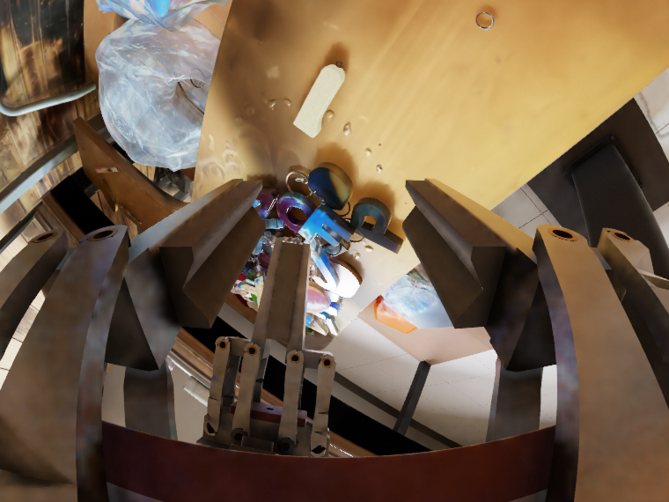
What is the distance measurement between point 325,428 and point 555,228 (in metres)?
0.162

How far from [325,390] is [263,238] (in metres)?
0.186

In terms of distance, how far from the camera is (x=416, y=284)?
1.025 meters

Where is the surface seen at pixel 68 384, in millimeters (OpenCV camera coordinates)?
(-20, 10, 16)

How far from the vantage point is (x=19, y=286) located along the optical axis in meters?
0.028

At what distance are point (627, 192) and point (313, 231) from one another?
659mm

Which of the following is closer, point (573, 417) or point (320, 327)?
point (573, 417)

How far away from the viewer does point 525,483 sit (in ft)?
0.046

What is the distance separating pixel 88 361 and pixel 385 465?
2.5 cm

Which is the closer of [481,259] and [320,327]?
[481,259]

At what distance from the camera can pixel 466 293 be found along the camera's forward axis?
0.062m

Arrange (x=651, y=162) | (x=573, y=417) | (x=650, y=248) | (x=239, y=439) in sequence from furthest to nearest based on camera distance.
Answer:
(x=651, y=162) > (x=650, y=248) > (x=239, y=439) > (x=573, y=417)

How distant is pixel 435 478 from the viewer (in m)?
0.016

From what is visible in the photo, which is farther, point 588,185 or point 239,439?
point 588,185

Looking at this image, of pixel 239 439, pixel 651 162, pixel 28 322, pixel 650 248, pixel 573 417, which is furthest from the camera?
pixel 28 322

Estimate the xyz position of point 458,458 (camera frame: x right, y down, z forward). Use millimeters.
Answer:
(9, 14, 17)

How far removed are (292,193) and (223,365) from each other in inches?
6.01

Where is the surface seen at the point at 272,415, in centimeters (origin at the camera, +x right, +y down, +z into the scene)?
(-3.7, 9.7, 16.4)

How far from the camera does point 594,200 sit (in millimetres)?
528

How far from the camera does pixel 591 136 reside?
1.912ft

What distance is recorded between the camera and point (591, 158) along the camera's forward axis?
1.986ft

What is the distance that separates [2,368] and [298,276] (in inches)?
47.86

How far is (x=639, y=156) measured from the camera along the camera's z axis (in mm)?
524
